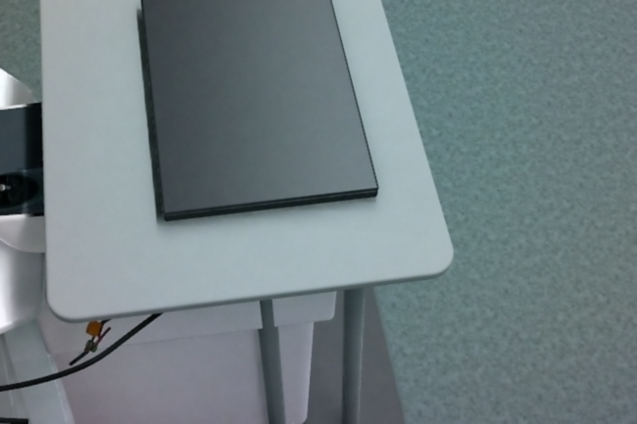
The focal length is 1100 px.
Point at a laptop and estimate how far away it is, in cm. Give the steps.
Position in the image: (240, 99)
Edges: (152, 109), (353, 87)
Size in the image = √((353 − 152)² + (109 − 87)²) = 202 px
Physical size ≈ 22.9 cm
Distance = focal length × physical size ÷ size in the image = 1100 × 22.9 ÷ 202 = 124.7 cm
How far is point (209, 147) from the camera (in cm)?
119.2
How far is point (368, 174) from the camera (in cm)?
116.9
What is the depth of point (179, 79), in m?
1.252
